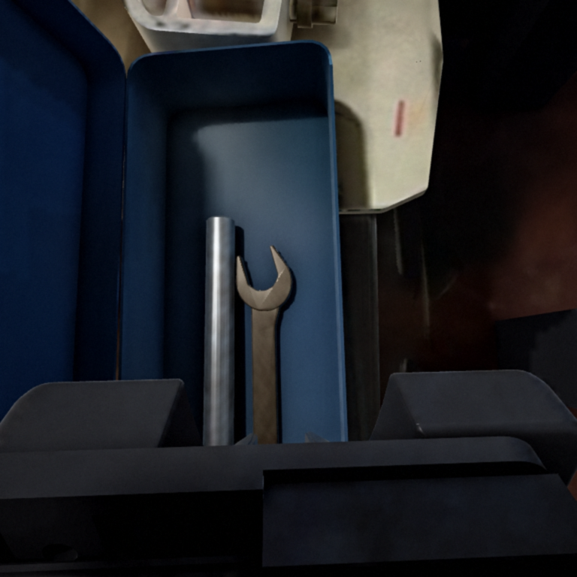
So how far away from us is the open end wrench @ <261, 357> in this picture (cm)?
It's 19.2 cm away.
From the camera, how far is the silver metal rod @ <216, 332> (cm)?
Approximately 18.5 cm.
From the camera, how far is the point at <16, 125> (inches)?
Somewhere near 5.7 in.
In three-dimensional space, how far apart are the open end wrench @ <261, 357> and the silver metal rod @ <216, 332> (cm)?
Around 2.4 cm, point to point.
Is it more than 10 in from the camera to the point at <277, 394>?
No.
